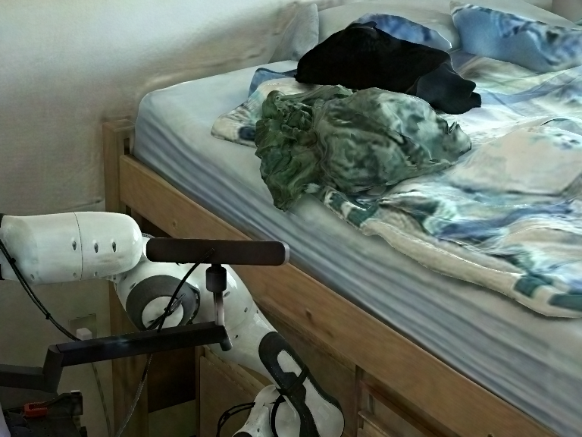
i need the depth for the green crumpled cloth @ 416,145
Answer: 2.50m
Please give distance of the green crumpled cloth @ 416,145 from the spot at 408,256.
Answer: 0.25m
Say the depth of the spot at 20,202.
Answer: 3.16m
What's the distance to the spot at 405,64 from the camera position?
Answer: 2.91m
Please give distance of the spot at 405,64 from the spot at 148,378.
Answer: 1.05m
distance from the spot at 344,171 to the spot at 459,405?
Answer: 0.48m
